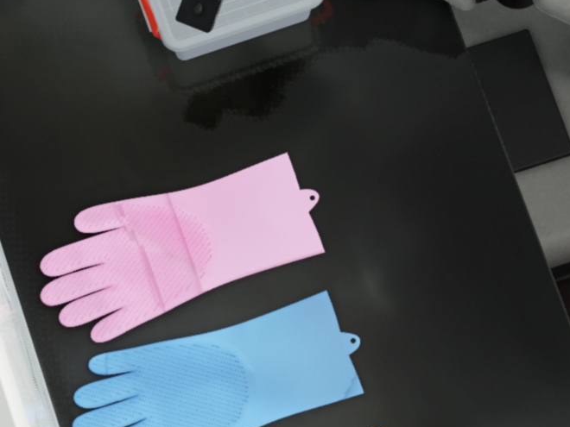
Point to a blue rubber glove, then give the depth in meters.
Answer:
(207,396), 3.008 meters

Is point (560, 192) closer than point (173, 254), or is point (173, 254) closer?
point (173, 254)

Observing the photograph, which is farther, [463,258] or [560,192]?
[560,192]

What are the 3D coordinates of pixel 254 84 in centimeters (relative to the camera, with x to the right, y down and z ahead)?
(-3.6, -15.3, 310.9)

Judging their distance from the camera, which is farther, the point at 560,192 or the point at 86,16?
the point at 560,192

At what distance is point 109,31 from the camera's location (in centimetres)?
312.3

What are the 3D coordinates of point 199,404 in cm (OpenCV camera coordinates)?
(-9.8, 21.8, 300.5)

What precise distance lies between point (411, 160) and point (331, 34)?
181mm

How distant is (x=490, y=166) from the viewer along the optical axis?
308.8cm

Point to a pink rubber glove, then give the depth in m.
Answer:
(163, 273), 3.042 m

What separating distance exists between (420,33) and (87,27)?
1.297 ft

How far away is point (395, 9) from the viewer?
10.284 feet

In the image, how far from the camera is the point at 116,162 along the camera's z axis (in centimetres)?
308.3

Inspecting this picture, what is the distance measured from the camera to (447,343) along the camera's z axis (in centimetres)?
303.5

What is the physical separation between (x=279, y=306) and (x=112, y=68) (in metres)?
0.35

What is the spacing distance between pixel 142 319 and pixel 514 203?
45.6cm

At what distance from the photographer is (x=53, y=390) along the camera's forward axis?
3.02 m

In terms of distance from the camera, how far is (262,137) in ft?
10.15

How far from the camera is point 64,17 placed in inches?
123.10
